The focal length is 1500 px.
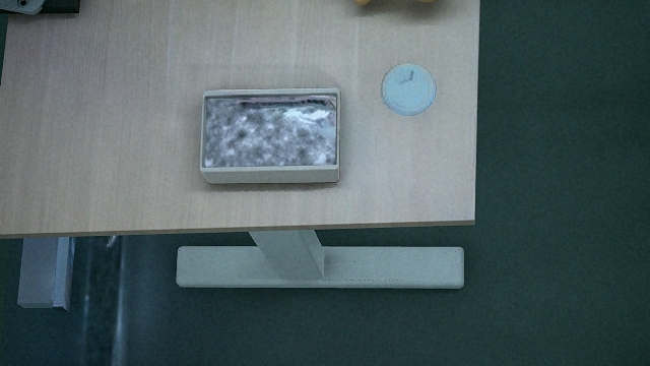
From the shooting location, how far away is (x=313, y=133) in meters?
1.978

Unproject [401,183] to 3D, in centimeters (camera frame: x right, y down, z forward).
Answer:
(10.2, 0.1, 199.4)

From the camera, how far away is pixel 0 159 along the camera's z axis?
2059 millimetres

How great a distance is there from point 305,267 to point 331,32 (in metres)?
0.682

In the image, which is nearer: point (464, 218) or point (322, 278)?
point (464, 218)

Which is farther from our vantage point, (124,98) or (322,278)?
(322,278)

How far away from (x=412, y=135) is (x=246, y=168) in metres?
0.229

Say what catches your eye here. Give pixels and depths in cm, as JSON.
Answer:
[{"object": "white box", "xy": [225, 174], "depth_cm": 198.5}, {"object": "mottled rectangular block", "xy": [250, 125], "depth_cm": 198.6}, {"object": "white round disc", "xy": [415, 86], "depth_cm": 202.5}]

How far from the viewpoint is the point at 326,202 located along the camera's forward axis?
1998 mm

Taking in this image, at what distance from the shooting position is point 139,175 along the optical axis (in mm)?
2033

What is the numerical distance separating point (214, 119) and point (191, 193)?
4.17 inches

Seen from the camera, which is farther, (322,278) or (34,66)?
(322,278)

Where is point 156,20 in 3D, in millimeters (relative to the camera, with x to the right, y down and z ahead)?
(-234, -226, 2089)

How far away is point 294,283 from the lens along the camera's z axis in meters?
2.743

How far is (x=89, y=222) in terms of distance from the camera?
2.023m

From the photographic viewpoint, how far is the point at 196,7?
6.853 ft

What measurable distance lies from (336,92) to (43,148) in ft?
1.361

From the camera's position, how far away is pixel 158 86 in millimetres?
2064
